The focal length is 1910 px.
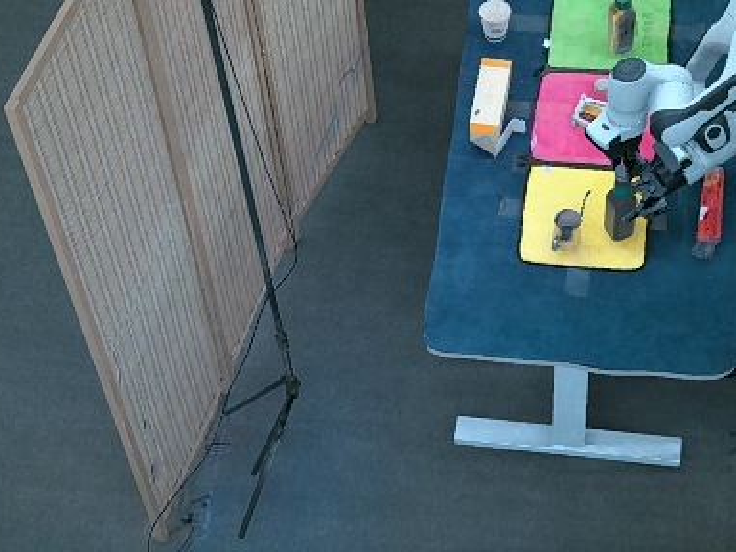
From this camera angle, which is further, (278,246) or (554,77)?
(278,246)

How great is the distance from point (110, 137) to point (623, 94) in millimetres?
1060

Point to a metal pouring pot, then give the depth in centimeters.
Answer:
(566, 227), 441.3 centimeters

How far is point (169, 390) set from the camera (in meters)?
4.618

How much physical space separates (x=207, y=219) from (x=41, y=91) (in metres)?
1.116

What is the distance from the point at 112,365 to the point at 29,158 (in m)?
0.797

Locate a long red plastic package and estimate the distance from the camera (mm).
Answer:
[712,188], 4431 mm

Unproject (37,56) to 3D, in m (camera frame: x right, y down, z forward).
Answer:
(-0.604, -0.401, 3.478)

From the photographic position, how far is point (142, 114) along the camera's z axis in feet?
13.230

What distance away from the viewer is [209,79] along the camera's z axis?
4393 mm

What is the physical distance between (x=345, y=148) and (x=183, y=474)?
1.133m

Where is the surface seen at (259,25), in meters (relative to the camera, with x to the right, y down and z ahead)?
(-0.262, -0.606, 4.619)

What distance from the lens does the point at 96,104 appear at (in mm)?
3784

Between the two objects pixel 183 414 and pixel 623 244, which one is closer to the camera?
pixel 623 244

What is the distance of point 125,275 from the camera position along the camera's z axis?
4152 mm

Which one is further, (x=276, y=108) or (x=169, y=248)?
(x=276, y=108)

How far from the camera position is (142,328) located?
170.66 inches

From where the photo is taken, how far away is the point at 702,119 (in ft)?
12.803

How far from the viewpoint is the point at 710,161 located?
14.050ft
